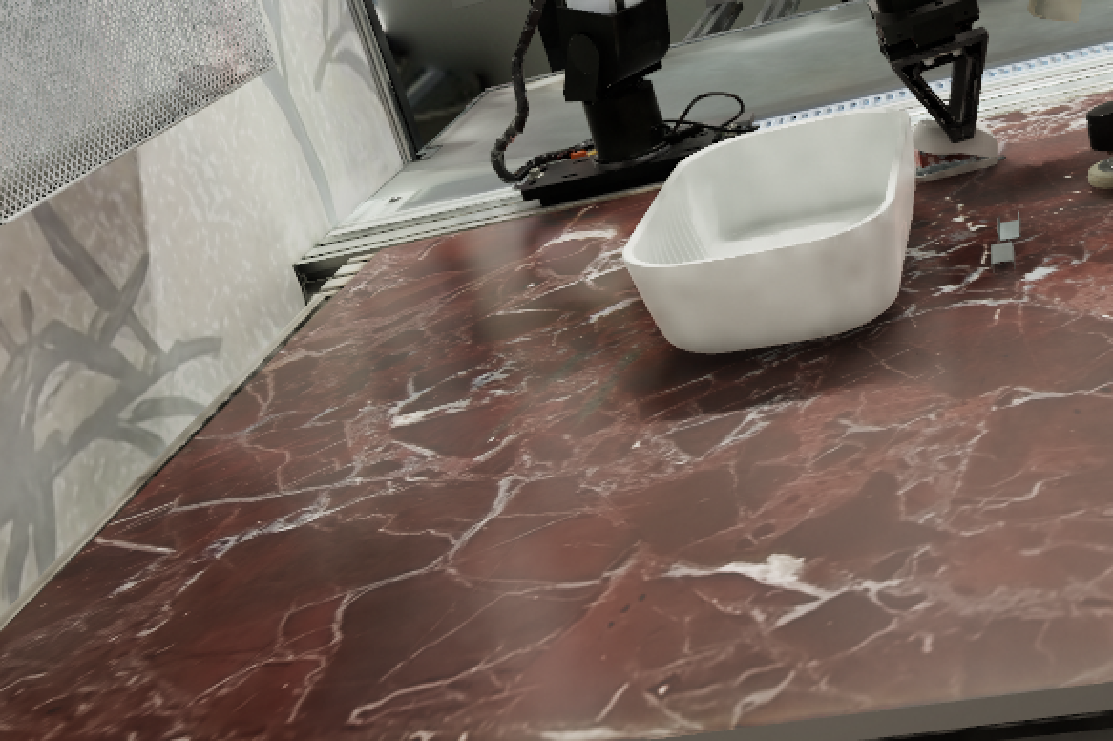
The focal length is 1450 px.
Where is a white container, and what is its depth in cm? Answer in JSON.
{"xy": [741, 222], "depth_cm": 102.9}
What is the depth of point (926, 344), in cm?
77.9
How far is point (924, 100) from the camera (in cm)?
98.5
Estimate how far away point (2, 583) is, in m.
0.879
